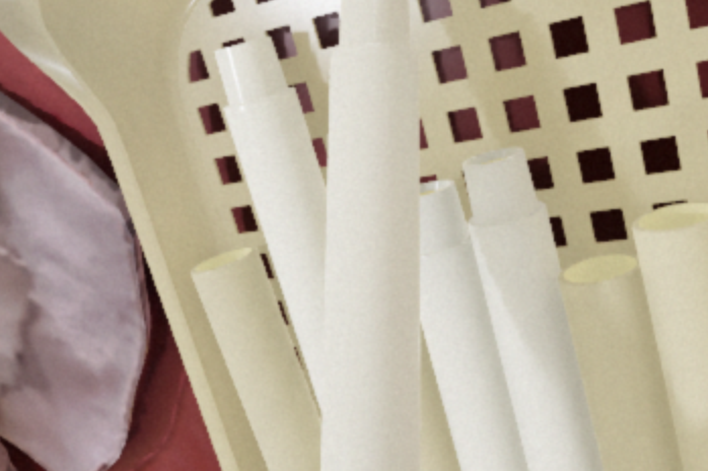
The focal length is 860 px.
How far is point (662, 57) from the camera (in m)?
0.19
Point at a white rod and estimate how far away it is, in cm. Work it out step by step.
Position in the image: (388, 130)
Edge pixels: (325, 332), (419, 332)
Apparent size = 419 - 325 = 94 px
True size ~ 1.9 cm
Depth = focal length * true size / apparent size = 860 * 1.9 / 94 = 17.4 cm
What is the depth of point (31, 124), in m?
0.29
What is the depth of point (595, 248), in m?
0.21
